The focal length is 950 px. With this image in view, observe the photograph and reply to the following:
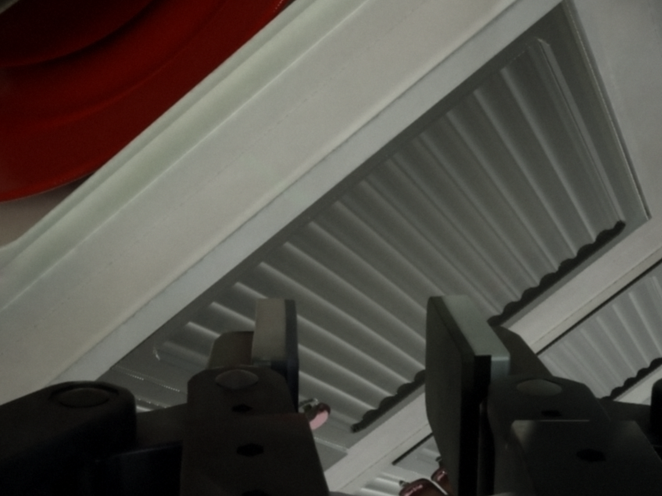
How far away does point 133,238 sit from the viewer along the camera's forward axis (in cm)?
28.0

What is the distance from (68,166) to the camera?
299 millimetres

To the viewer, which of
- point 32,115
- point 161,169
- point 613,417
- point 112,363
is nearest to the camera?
point 613,417

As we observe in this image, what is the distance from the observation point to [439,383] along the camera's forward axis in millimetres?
145

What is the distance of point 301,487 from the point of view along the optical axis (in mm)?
78

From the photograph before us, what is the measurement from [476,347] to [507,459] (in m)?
0.033

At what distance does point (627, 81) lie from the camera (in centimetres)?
35.9

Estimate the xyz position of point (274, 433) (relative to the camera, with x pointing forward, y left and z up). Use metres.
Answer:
(0.089, 0.005, -0.017)

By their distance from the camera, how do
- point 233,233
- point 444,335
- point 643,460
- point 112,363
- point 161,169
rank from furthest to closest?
1. point 112,363
2. point 233,233
3. point 161,169
4. point 444,335
5. point 643,460

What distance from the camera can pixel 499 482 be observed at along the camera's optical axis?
0.102 meters

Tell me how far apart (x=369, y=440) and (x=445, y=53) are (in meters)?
0.274

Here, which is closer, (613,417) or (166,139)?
(613,417)

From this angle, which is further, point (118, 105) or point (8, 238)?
point (8, 238)

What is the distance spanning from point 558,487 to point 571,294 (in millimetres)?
431

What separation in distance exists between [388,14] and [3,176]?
5.55 inches

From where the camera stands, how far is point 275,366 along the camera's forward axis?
12.3 centimetres

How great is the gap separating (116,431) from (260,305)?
0.158ft

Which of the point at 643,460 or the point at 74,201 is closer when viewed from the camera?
the point at 643,460

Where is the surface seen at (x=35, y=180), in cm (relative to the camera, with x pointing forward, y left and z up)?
(30.3, 9.5, 2.2)

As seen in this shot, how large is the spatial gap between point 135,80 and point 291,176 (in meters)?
0.078

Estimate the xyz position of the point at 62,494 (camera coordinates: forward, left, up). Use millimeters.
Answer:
(103, 30, -27)

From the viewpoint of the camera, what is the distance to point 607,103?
0.371m

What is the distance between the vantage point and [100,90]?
1.123 feet
